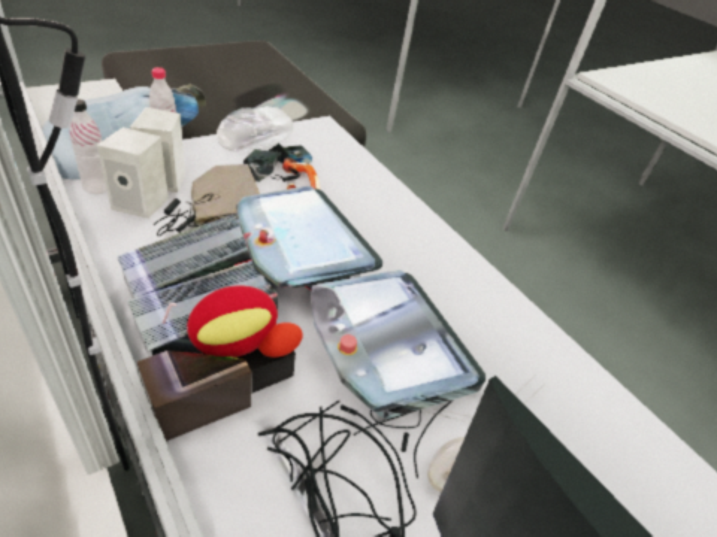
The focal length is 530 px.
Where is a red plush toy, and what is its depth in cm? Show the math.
Location: (245, 328)
Edge pixels: (243, 284), (245, 354)
Apparent span = √((245 − 243)² + (354 − 284)²) = 70 px
Physical span ≈ 11.3 cm
Depth = focal length × physical span / apparent span = 530 × 11.3 / 70 = 85.6 cm
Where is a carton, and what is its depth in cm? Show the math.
Location: (124, 152)
Edge pixels: (127, 128), (138, 216)
Apparent span = √((138 − 127)² + (216 − 128)²) = 89 px
Physical span ≈ 19.4 cm
Depth = focal length × physical span / apparent span = 530 × 19.4 / 89 = 115.5 cm
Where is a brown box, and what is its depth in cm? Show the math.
Location: (184, 396)
Edge pixels: (149, 402), (247, 365)
Apparent span = √((247 − 149)² + (402 − 365)²) = 105 px
Physical span ≈ 15.2 cm
Depth = focal length × physical span / apparent span = 530 × 15.2 / 105 = 76.7 cm
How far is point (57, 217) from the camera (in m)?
0.496
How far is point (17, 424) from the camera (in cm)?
73.4
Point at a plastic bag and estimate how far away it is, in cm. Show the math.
Location: (248, 130)
Edge pixels: (216, 131), (292, 126)
Apparent span = √((292 − 216)² + (131 − 126)²) = 76 px
Physical span ≈ 22.7 cm
Depth = focal length × physical span / apparent span = 530 × 22.7 / 76 = 158.3 cm
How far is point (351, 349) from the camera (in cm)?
93.3
